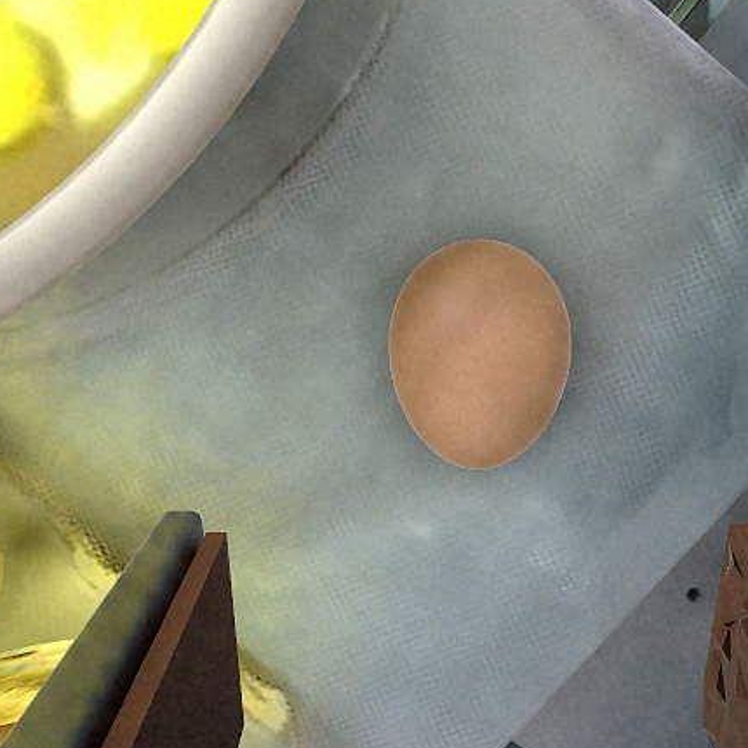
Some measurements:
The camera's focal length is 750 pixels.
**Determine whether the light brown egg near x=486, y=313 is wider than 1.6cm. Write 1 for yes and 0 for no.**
1

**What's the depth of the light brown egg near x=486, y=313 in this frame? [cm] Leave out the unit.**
15.2

